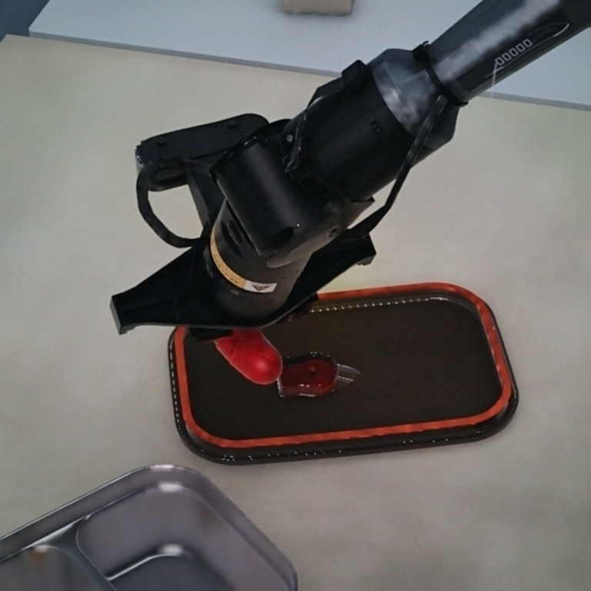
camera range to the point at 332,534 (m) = 1.133
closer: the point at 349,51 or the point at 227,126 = point at 227,126
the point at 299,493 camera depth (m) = 1.161
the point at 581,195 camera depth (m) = 1.392
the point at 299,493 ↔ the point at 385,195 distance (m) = 0.320
